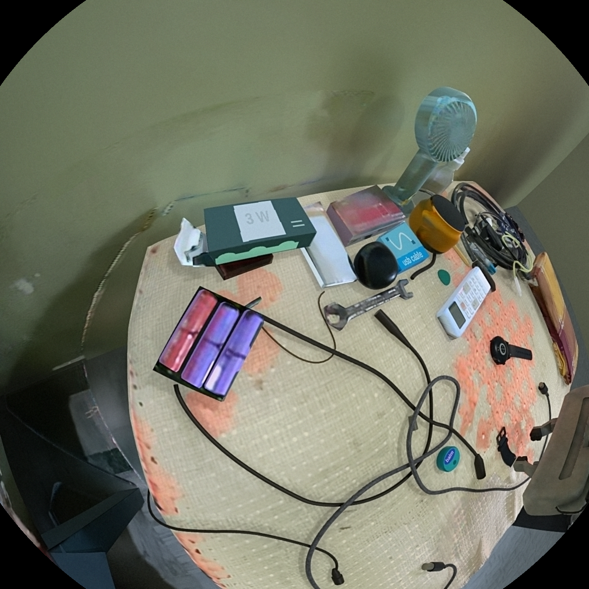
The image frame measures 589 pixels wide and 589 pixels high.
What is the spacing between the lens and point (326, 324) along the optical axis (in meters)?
0.246

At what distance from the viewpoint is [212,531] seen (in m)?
0.134

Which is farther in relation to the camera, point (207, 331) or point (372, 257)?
point (372, 257)

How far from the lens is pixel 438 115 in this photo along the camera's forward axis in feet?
0.632

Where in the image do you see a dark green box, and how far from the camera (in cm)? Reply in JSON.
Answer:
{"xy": [284, 220], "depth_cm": 23.9}

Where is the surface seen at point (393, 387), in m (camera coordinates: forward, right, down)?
(0.230, 0.102, 0.096)

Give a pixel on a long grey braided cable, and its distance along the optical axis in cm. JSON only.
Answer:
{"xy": [412, 426], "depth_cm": 20.7}

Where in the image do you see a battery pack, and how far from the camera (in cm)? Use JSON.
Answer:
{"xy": [216, 337], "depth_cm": 17.2}

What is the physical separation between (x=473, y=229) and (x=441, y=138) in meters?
0.201

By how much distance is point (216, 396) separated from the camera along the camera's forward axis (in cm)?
16.1

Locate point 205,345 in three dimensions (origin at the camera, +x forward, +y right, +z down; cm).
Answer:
(16.8, -6.3, 3.7)

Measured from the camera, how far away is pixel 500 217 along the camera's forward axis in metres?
0.416

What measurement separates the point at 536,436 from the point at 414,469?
0.226 metres

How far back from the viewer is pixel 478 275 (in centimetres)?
31.9

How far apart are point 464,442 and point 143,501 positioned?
0.768 m

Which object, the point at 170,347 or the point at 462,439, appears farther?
the point at 462,439

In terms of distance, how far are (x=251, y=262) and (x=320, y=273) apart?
7.2 cm

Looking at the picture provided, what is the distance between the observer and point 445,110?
188 mm

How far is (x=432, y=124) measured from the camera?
20.3 cm

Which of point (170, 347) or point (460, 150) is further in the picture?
point (460, 150)
